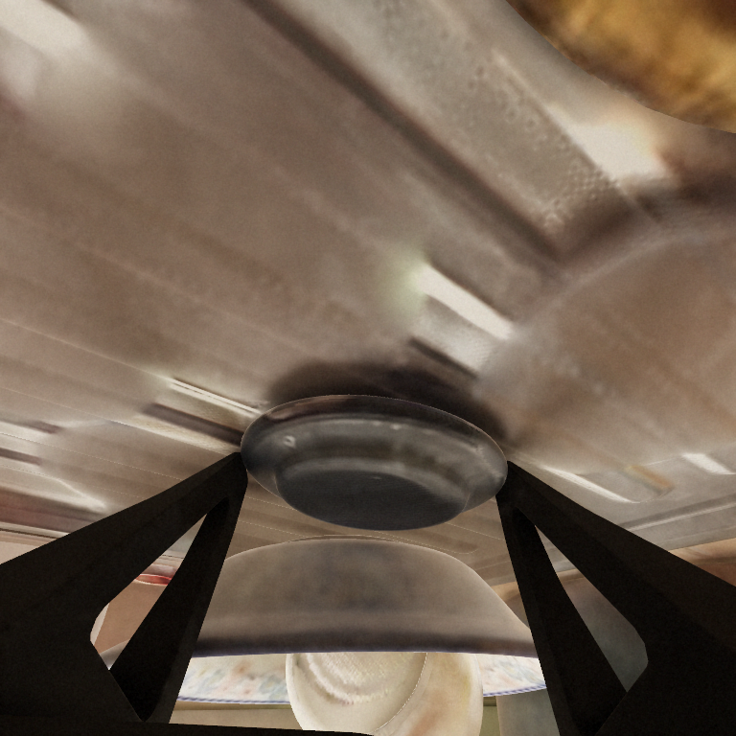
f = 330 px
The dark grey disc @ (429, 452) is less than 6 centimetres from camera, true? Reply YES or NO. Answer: NO
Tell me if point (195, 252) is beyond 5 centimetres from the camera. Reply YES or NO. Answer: YES
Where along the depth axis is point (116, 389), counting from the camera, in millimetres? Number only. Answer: 99
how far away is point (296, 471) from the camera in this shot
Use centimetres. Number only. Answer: 9.6
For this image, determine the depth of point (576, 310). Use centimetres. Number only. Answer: 7.0
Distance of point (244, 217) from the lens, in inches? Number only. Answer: 2.4
